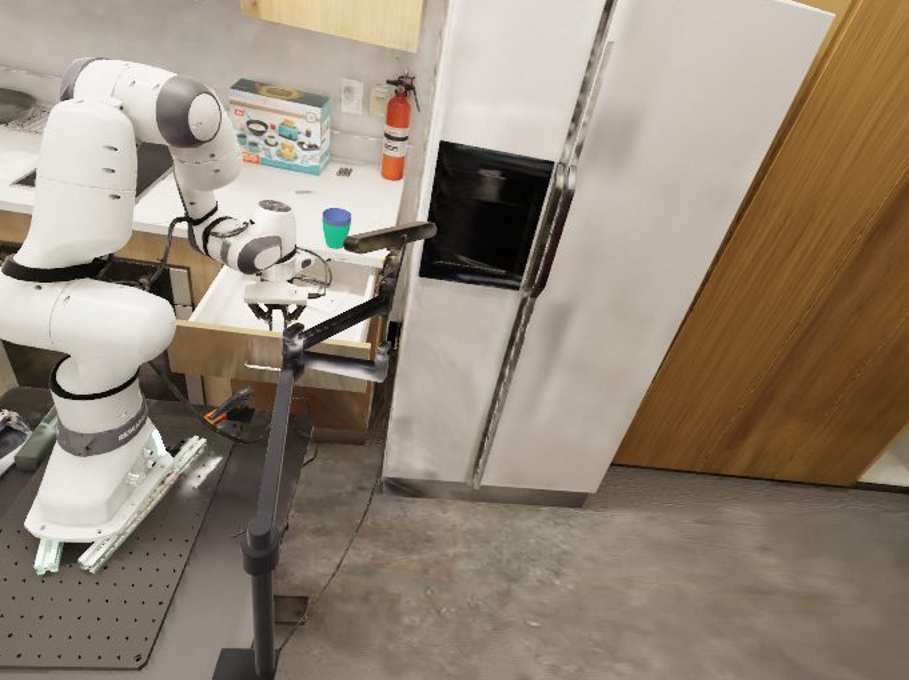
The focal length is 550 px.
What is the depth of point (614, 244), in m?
1.38
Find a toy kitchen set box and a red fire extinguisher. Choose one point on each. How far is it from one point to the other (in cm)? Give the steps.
Toy kitchen set box: pixel (288, 136), depth ≈ 178.4 cm
Red fire extinguisher: pixel (398, 110), depth ≈ 181.6 cm
Offset in the image plane ≈ 36.4 cm
Depth offset = 181.6 - 178.4 = 3.2 cm
Total distance = sqrt(offset in the image plane^2 + depth offset^2) = sqrt(36.4^2 + 3.2^2) = 36.5 cm
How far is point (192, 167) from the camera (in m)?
0.93
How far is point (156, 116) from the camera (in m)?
0.76
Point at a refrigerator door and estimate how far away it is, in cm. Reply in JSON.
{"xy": [454, 372], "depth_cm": 160.2}
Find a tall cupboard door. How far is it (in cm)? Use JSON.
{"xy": [776, 427], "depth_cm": 213.4}
